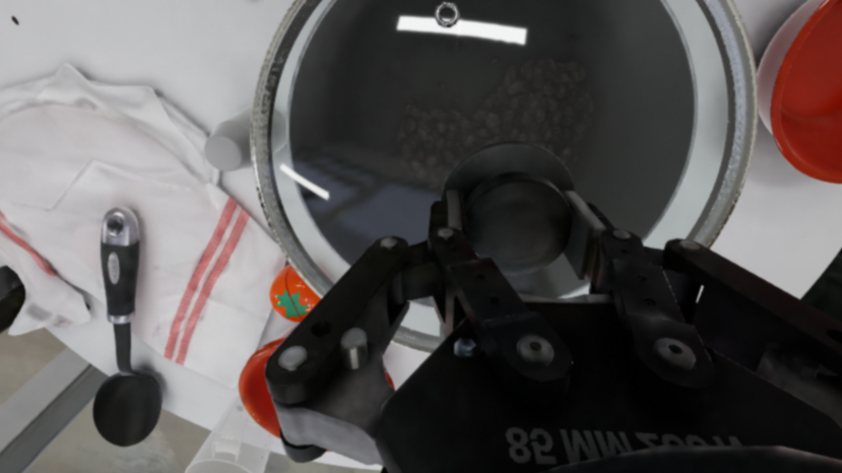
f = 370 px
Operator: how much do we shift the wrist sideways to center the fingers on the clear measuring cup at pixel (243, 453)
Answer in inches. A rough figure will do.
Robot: Left 10 in.
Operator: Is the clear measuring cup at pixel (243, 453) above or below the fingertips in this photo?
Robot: Below.
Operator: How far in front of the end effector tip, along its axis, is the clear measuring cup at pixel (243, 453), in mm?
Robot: 102 mm.
